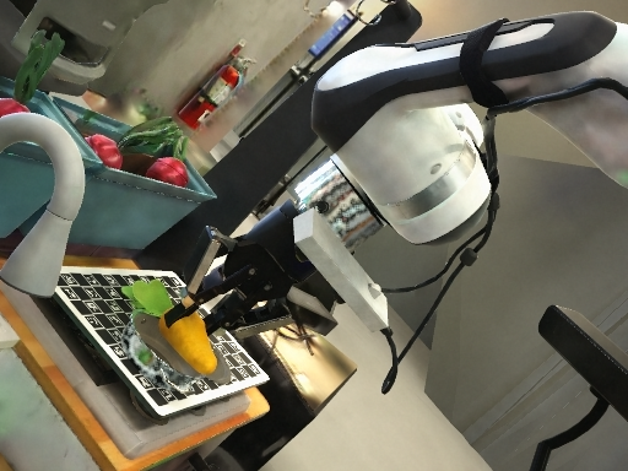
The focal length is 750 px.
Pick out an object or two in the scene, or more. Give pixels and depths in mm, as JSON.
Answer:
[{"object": "red radish", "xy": [31, 80], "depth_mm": 645}, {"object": "orange carrot", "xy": [191, 337], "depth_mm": 712}, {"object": "grey faucet", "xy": [43, 245], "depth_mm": 503}]

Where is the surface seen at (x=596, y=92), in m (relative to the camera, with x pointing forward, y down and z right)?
(0.459, -0.087, 0.173)

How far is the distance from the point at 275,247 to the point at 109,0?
1.610 m

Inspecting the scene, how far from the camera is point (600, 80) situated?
0.439m

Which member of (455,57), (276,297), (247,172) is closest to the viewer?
(455,57)

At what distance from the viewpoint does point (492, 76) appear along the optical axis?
19.72 inches

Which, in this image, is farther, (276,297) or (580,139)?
(276,297)

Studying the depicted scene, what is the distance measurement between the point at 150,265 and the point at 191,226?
0.083m

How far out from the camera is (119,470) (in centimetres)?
66.8

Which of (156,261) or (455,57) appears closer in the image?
(455,57)

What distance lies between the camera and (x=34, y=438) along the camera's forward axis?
0.688 m

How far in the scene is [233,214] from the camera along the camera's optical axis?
3.365 feet

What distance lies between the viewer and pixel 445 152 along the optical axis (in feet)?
1.994

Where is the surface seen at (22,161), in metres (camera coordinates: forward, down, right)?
(0.628, -0.062, -0.244)

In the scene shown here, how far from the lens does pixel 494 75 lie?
49.9 cm

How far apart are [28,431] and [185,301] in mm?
184

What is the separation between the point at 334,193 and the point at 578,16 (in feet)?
0.937

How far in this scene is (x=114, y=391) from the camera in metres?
0.728
